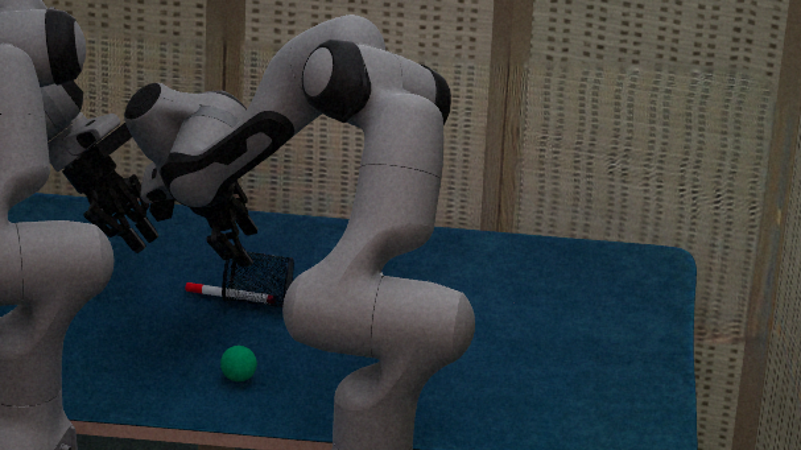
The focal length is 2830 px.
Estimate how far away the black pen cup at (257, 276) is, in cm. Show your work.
Physical span ≈ 7.9 cm
Edge pixels: (255, 303), (260, 253)
Span in the image = √((260 - 255)² + (303 - 253)²) = 50 px
Depth = focal length × physical span / span in the image = 2830 × 7.9 / 50 = 447.1 cm
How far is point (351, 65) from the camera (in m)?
3.77
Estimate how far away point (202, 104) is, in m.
4.13
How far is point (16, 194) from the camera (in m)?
3.81
